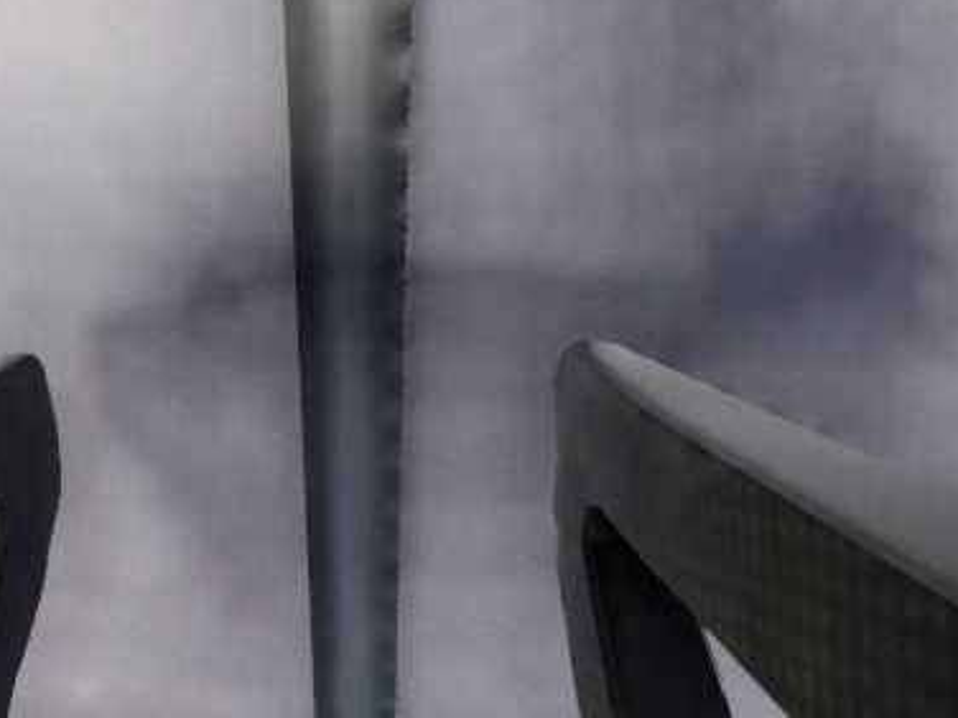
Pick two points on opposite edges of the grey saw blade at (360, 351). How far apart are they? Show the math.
Actual size ≈ 1.0 cm
Edge pixels: (298, 351), (402, 351)
Size in the image = 402 - 298 = 104 px
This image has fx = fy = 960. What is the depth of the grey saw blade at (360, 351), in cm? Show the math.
Depth = focal length * actual size / size in the image = 960 * 1.0 / 104 = 9.2 cm
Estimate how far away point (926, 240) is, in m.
0.088
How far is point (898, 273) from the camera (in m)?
0.090
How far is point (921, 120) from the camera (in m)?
0.082
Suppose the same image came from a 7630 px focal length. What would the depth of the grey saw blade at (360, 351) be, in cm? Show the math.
Depth = focal length * actual size / size in the image = 7630 * 1.0 / 104 = 73.4 cm
